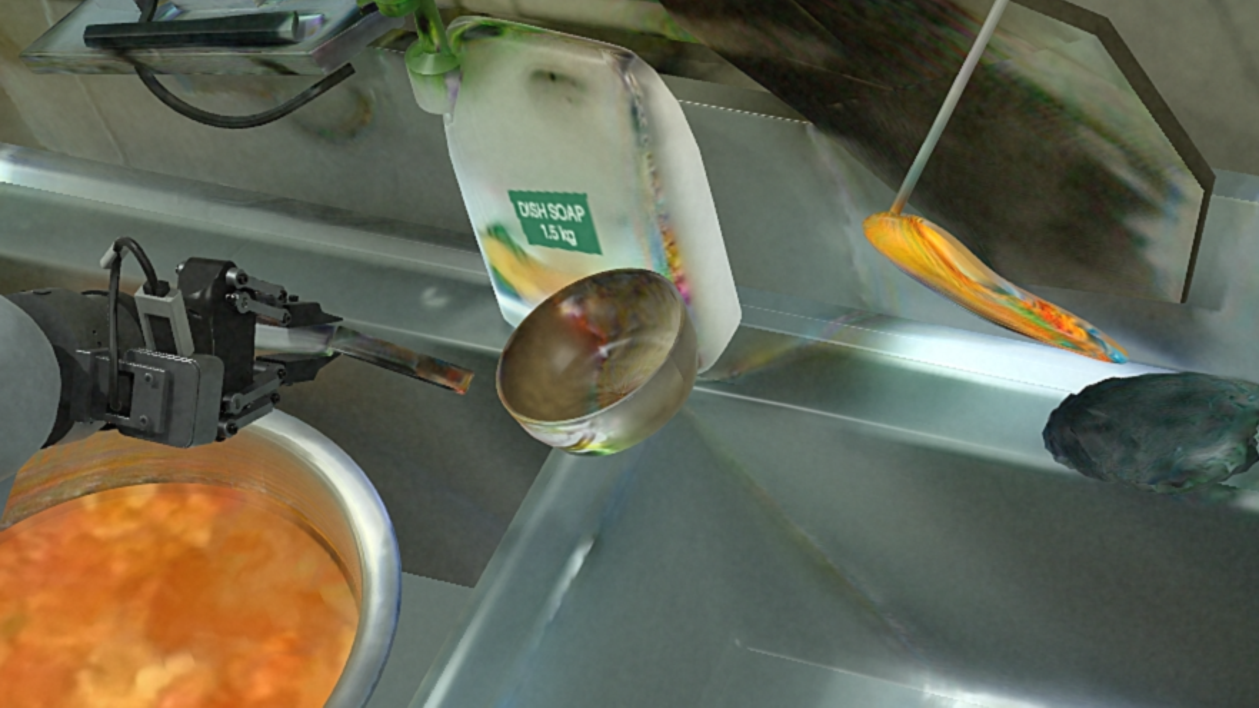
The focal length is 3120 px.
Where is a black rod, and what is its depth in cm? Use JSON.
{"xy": [273, 26], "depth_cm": 187.8}
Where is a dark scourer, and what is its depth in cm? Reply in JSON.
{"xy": [1095, 438], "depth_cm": 177.3}
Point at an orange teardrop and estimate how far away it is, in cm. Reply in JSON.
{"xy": [993, 293], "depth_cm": 161.9}
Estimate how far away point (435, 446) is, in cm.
201.5
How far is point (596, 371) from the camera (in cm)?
167.5
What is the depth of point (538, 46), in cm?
176.9
